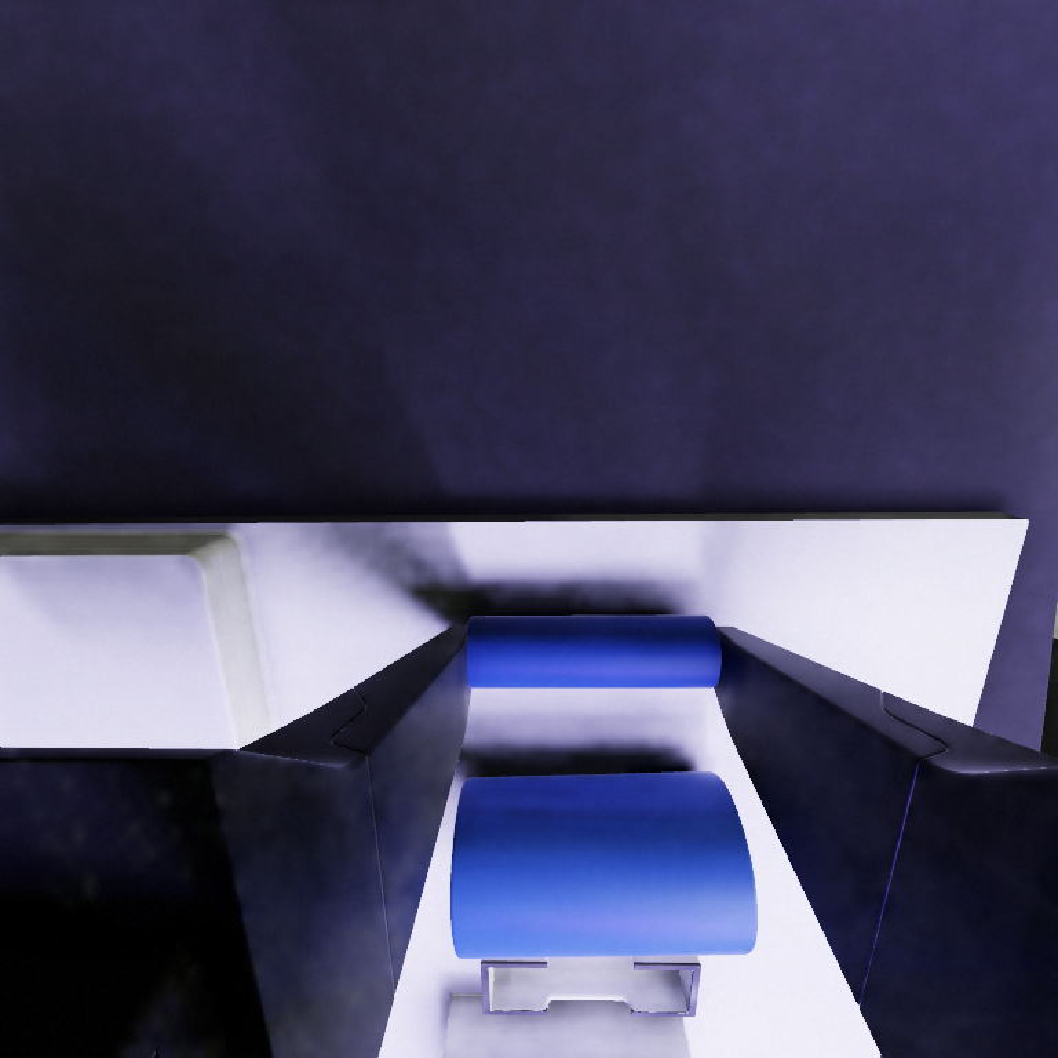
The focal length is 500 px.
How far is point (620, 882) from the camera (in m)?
0.095
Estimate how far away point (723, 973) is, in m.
0.143
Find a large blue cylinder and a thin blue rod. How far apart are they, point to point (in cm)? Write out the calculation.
Large blue cylinder: pixel (627, 874), depth ≈ 9.6 cm
Thin blue rod: pixel (597, 666), depth ≈ 9.7 cm
Gap in the image plane ≈ 4.0 cm
Depth gap = 9.7 - 9.6 = 0.1 cm
Total distance = sqrt(gap in the image plane^2 + depth gap^2) = sqrt(4.0^2 + 0.1^2) = 4.0 cm
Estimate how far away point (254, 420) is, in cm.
10.8
